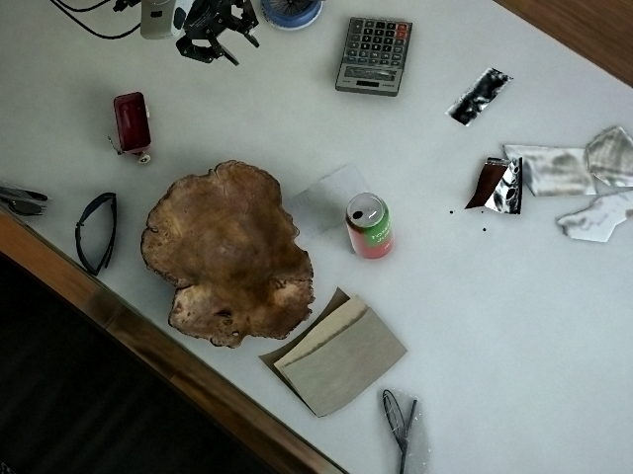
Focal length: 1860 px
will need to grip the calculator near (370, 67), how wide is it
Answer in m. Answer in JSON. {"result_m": 0.10}
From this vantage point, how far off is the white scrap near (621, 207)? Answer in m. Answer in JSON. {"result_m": 2.83}
